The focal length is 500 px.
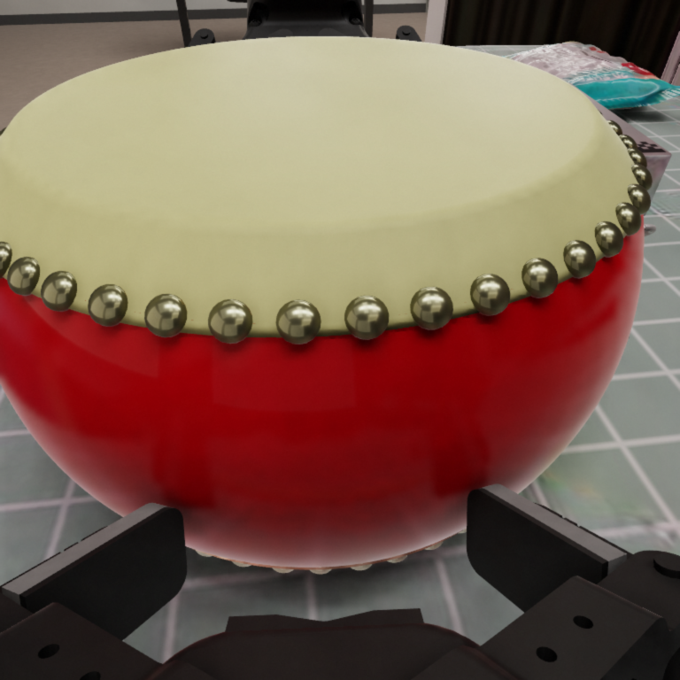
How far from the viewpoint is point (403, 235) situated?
0.10 m

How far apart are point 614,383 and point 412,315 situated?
19.2cm

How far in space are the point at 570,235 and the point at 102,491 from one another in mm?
133

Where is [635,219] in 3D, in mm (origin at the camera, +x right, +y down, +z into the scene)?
(72, -29, 123)

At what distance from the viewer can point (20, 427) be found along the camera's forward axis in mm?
226

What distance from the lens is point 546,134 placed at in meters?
0.14

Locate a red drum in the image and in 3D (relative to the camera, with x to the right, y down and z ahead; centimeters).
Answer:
(452, 248), at (2.3, -1.9, 10.2)

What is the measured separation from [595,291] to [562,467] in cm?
11.7

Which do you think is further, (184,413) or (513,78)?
(513,78)

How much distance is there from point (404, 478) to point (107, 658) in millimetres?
67

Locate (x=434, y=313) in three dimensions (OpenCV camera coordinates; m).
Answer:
(0.018, -0.005, 0.096)

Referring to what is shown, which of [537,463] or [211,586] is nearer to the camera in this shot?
[537,463]

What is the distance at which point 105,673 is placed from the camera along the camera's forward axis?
2.45 inches

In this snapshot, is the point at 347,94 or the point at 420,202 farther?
the point at 347,94

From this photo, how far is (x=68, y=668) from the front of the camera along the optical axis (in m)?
0.06

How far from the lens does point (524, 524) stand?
4.26 inches

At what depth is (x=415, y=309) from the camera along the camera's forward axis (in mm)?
97

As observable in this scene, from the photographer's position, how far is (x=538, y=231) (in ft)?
0.36
